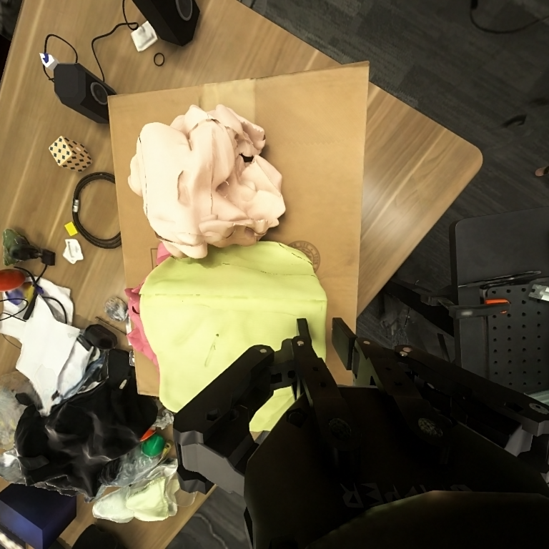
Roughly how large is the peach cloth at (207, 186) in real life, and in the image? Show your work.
Real size ≈ 14.5 cm
Opposite edges: (180, 115), (230, 244)
Size in pixels = √((230 − 180)² + (244 − 115)²) = 138 px
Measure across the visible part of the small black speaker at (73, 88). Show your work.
Real size ≈ 9.7 cm
Opposite edges: (65, 105), (85, 67)
Size in pixels = √((85 − 65)² + (105 − 67)²) = 43 px
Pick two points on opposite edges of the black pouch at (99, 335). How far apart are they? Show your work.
Real size ≈ 10.5 cm
Opposite edges: (88, 325), (113, 348)
Size in pixels = √((113 − 88)² + (348 − 325)²) = 34 px
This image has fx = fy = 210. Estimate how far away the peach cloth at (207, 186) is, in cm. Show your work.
Depth = focal length × real size / size in pixels = 210 × 14.5 / 138 = 22.1 cm
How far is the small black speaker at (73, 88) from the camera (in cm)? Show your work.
Depth = focal length × real size / size in pixels = 210 × 9.7 / 43 = 47.4 cm
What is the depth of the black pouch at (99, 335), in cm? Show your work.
Depth = focal length × real size / size in pixels = 210 × 10.5 / 34 = 64.9 cm
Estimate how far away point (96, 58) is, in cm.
55.4
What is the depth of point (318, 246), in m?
0.279
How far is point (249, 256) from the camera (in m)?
0.259
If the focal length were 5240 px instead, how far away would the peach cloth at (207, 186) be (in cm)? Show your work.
Depth = focal length × real size / size in pixels = 5240 × 14.5 / 138 = 550.6 cm
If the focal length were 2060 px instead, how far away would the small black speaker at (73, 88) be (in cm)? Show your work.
Depth = focal length × real size / size in pixels = 2060 × 9.7 / 43 = 464.7 cm
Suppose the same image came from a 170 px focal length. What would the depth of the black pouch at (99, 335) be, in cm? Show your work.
Depth = focal length × real size / size in pixels = 170 × 10.5 / 34 = 52.5 cm
